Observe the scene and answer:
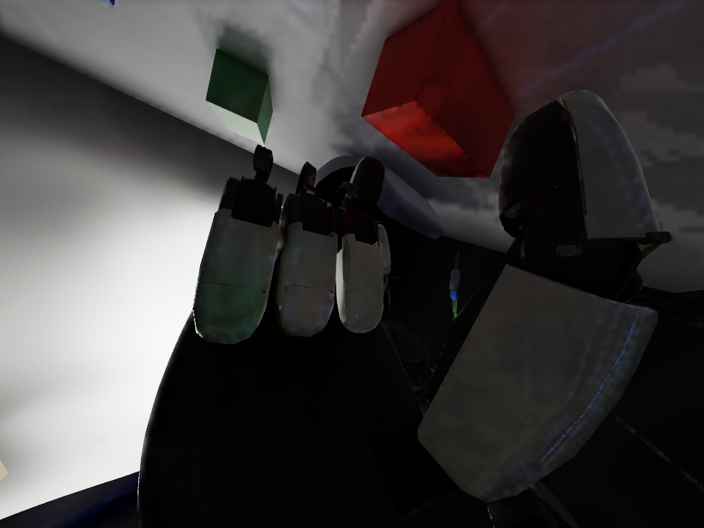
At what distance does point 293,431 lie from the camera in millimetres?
62

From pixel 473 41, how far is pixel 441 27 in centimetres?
1.6

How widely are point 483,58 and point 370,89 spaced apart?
4.0cm

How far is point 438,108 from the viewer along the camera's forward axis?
74mm

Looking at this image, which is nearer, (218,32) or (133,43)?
(218,32)

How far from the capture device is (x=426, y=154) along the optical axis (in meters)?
0.103

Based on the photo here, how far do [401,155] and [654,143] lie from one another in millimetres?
137

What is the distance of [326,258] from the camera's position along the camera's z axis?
2.63 inches

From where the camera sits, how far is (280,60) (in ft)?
0.399

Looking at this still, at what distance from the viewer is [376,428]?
7.1cm

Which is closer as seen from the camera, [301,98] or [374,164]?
[374,164]

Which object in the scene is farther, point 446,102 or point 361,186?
point 361,186

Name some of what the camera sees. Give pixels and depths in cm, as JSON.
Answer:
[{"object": "green rectangular block", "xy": [240, 111], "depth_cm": 14.0}, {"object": "red rectangular block", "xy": [438, 69], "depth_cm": 6.9}]

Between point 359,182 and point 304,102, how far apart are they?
84 millimetres

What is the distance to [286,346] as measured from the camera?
0.275ft

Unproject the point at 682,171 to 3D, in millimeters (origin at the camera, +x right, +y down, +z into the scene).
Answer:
(149, -42, 102)

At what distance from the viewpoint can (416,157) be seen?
0.364 ft

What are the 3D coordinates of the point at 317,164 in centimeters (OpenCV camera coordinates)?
(-5.3, -15.2, 34.4)
